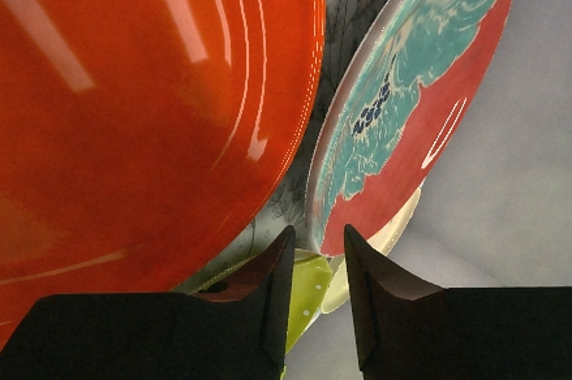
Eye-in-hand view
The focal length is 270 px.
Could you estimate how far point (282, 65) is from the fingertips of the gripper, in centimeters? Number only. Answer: 7.7
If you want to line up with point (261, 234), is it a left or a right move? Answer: left
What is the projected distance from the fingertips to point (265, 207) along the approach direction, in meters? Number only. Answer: 0.013
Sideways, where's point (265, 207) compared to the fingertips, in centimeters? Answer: 3.1 to the left
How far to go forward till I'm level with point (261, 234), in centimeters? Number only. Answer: 0.8
